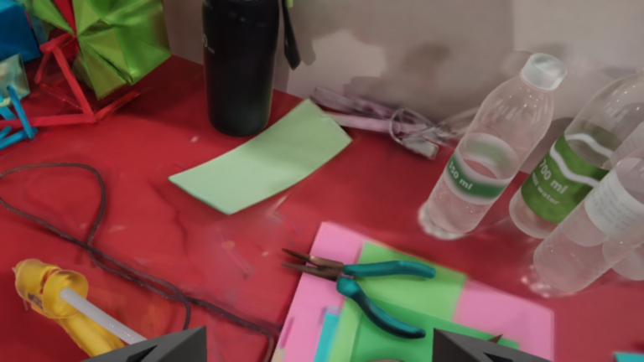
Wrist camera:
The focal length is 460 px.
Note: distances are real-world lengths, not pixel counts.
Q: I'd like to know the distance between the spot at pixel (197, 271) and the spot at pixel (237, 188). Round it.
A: Approx. 0.10 meters
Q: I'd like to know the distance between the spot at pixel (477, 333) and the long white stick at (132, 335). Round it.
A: Approx. 0.32 meters
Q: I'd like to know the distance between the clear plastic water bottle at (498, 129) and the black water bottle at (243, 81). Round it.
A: Approx. 0.27 meters
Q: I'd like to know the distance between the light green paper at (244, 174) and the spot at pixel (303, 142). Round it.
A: Approx. 0.09 meters
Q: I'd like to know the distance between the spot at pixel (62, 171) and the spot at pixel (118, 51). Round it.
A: Approx. 0.14 meters
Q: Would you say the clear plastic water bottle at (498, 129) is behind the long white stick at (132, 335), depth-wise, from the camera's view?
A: Yes
